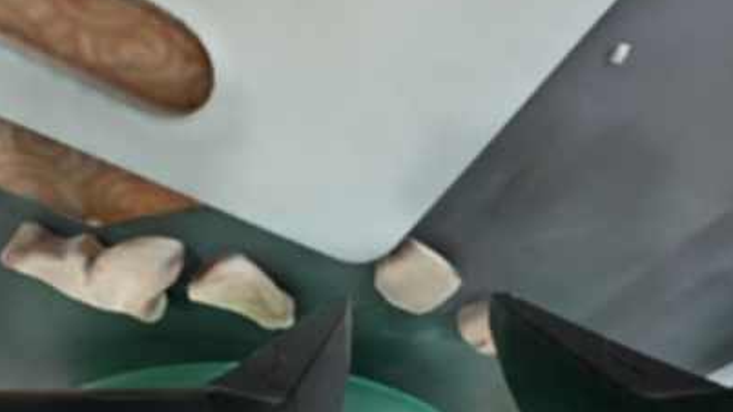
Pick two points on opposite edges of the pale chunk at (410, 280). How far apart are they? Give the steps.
True span: about 2.2 cm
Edge pixels: (390, 301), (437, 254)
Apparent span = sqrt((437 - 390)^2 + (301 - 254)^2) = 66 px
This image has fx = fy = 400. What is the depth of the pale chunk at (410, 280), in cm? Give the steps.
Depth = focal length * true span / apparent span = 400 * 2.2 / 66 = 13.3 cm
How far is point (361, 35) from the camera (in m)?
0.08
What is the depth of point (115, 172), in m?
0.11
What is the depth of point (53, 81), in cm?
8.9
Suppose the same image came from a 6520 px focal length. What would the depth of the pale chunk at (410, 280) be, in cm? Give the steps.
Depth = focal length * true span / apparent span = 6520 * 2.2 / 66 = 217.3 cm
